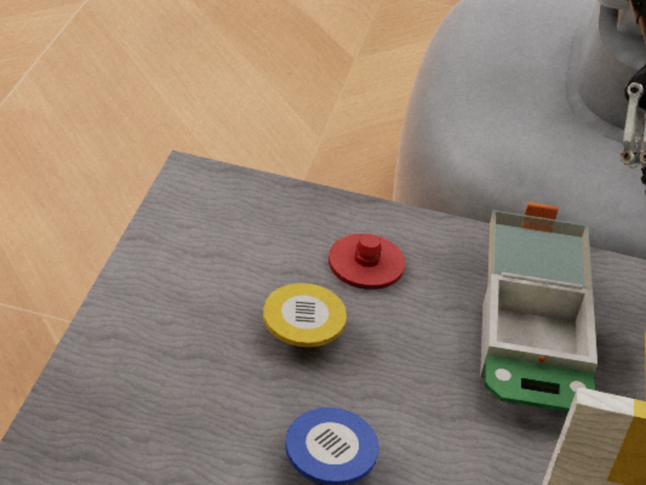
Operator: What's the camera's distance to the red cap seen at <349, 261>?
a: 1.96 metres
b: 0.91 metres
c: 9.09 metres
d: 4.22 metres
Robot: b
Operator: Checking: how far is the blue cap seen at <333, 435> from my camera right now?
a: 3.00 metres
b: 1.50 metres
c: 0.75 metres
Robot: c
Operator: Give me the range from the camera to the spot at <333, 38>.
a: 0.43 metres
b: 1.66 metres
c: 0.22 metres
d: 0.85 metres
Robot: b
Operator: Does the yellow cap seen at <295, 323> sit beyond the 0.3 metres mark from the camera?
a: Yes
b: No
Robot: a
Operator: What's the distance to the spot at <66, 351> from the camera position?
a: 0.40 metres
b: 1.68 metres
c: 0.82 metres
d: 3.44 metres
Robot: c
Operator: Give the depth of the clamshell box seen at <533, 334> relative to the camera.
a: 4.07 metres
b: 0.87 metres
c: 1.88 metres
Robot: b
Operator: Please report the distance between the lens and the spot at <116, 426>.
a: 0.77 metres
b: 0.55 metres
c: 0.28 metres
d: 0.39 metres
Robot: a
